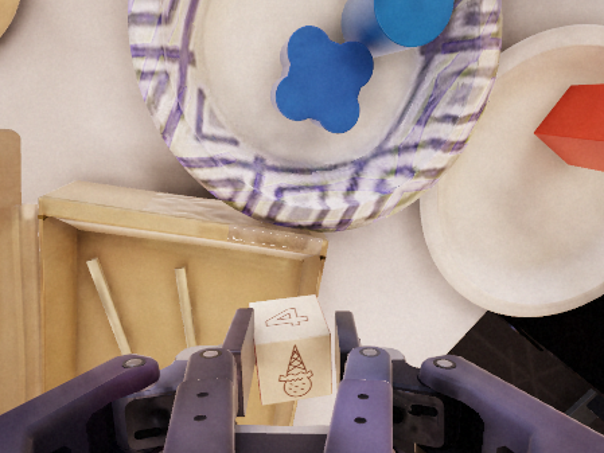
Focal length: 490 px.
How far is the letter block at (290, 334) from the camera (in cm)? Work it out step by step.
Real span ~ 3.8 cm
Endpoints: (286, 298), (299, 399)
Apparent span = sqrt((299 - 286)**2 + (399 - 298)**2) = 102 px
Depth = focal length * real span / apparent span = 490 * 3.8 / 102 = 18.3 cm
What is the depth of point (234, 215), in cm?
22.6
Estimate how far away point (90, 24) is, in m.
0.217
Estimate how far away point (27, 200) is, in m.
0.239
